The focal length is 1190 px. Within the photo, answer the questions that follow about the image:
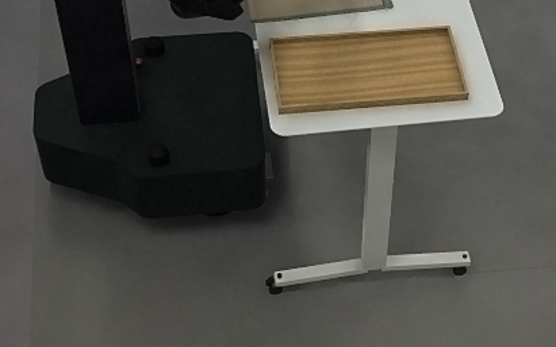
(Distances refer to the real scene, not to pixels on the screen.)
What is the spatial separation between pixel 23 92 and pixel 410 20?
156.2 cm

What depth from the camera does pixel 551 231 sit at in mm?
3768

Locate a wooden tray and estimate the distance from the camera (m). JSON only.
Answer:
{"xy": [295, 68], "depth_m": 3.129}

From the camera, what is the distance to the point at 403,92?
3.064 metres

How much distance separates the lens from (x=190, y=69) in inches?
150.45

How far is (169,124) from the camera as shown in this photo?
12.017ft

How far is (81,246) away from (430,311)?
1.097 m

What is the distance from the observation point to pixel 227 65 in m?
3.831

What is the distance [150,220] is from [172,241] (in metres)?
0.110

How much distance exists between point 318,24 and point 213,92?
610 mm

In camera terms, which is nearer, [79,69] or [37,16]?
[79,69]

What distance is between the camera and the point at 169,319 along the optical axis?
140.19 inches

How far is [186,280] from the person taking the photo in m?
3.656

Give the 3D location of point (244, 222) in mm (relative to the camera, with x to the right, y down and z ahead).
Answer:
(-107, 155, 3805)

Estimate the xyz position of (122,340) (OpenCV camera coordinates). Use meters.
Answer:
(-0.452, 0.489, 3.512)

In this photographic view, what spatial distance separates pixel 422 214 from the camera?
12.537ft

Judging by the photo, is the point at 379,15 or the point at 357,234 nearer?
the point at 379,15

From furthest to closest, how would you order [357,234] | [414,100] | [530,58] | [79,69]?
[530,58] > [357,234] > [79,69] > [414,100]
